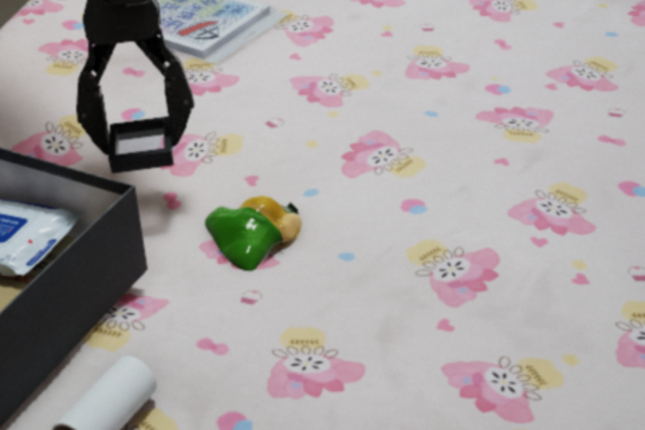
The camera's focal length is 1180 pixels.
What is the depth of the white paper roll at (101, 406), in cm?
103.6
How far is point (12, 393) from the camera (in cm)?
104.8
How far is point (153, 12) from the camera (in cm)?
125.6
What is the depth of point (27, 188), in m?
1.25
